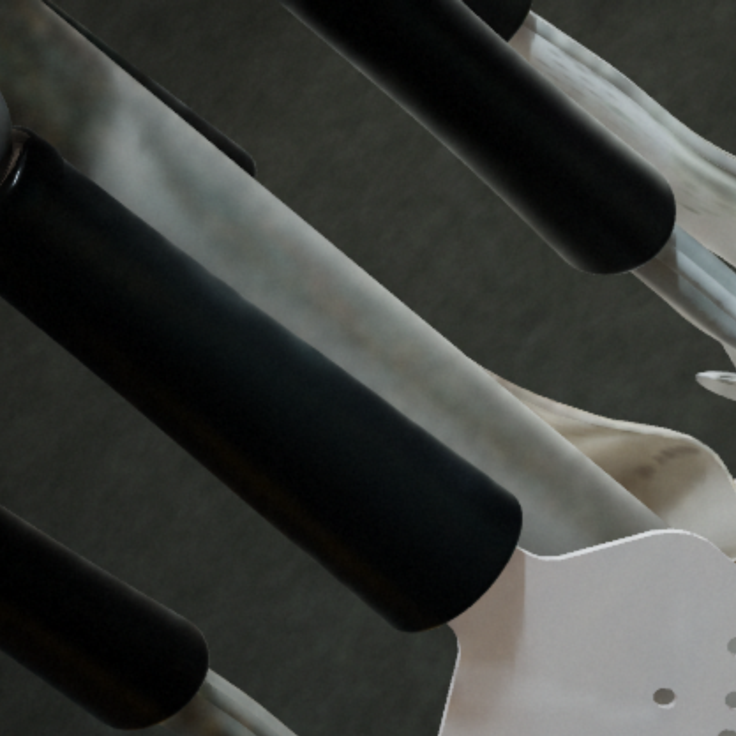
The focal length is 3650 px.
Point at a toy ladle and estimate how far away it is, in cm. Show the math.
Position in the image: (163, 685)
Endpoints: (112, 727), (182, 616)
Apparent size = √((182 - 112)² + (727 - 616)²) = 131 px
True size ≈ 1.2 cm
Distance = focal length × true size / apparent size = 3650 × 1.2 / 131 = 33.4 cm
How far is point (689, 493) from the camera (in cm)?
40.8
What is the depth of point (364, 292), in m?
0.336
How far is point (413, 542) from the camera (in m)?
0.305
